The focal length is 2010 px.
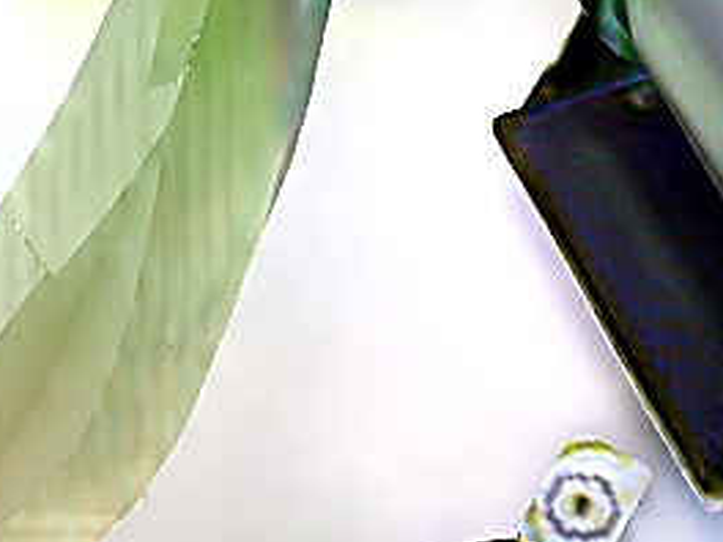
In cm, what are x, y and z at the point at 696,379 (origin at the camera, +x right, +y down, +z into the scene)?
(5.7, 1.8, 34.5)

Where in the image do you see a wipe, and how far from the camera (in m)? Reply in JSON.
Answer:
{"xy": [36, 368], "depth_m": 0.146}

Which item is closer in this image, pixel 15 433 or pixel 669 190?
pixel 15 433

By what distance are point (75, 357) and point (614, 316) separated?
8.41 inches

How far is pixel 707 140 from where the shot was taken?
319 millimetres

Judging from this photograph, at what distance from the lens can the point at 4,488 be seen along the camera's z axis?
0.149m

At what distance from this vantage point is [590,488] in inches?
13.40

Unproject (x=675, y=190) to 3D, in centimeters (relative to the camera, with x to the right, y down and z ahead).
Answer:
(5.6, -1.4, 36.0)

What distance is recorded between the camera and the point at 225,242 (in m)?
0.143

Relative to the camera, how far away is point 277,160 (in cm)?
15.2

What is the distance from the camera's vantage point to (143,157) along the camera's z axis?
13.8cm

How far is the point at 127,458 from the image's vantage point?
14.7 centimetres

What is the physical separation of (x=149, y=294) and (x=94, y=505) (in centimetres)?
1.8

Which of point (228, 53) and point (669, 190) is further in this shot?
point (669, 190)

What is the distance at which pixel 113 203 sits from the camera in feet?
0.456

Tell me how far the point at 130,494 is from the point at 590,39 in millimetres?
223

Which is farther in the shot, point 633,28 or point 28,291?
point 633,28

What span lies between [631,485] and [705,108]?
6.7cm
